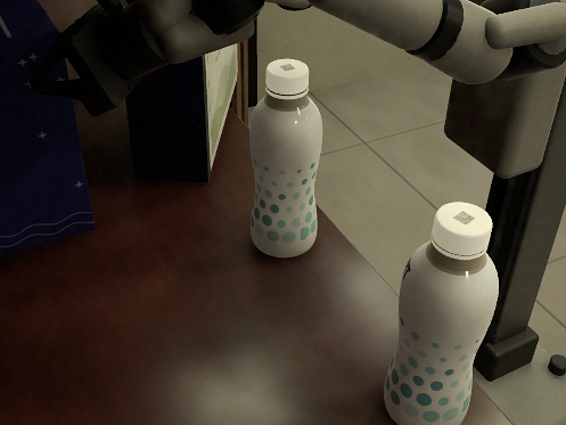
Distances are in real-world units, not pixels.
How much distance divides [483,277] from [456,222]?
0.150 ft

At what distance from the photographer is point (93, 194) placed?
85.5 centimetres

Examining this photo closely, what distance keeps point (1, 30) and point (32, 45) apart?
3.2 centimetres

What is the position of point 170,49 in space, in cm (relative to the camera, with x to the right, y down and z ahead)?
(-9.2, -13.3, 60.4)

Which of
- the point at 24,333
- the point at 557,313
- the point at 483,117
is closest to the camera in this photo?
the point at 24,333

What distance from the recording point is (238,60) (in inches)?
94.54

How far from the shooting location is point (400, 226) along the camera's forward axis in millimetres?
2324

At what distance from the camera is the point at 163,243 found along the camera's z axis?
789mm

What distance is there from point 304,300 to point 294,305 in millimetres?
13

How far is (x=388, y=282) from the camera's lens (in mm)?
2122

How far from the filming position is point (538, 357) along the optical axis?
64.67 inches

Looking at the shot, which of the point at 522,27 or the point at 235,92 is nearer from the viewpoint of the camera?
the point at 522,27

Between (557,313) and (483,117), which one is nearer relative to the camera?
(483,117)

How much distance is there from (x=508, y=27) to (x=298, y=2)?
1.874 feet

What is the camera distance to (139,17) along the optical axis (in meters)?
0.595

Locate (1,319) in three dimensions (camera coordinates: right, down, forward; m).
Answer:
(-0.263, 0.100, 0.699)

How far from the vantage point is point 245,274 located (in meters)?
0.754

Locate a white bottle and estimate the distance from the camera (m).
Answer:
(429, 285), 0.512 m
